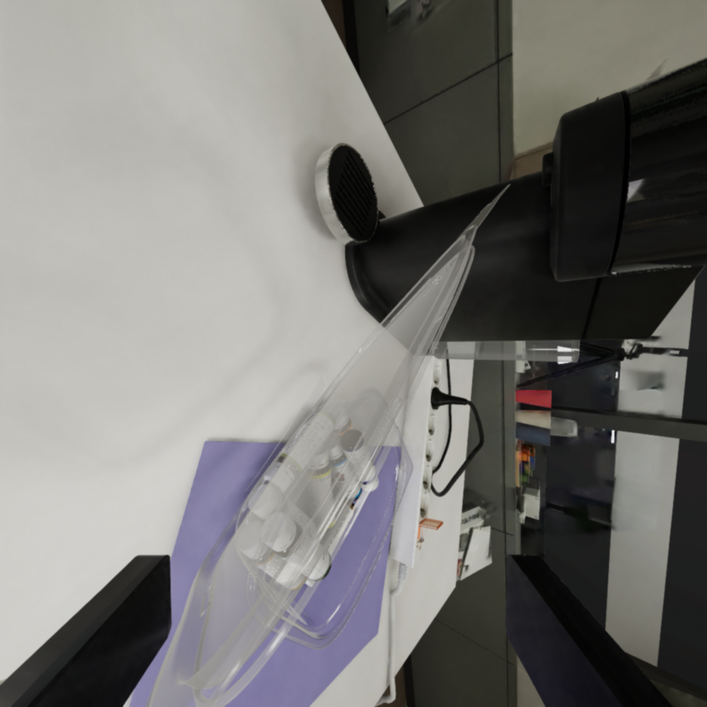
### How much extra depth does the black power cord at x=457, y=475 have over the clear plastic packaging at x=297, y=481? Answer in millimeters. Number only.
281

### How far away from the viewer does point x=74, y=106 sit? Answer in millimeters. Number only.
138

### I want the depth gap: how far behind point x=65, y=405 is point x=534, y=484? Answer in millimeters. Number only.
1452

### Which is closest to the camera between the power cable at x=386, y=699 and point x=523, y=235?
point x=523, y=235

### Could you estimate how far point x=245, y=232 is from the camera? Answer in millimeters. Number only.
216

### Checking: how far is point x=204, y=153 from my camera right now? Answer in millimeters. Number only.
189

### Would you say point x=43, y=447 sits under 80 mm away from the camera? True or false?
False

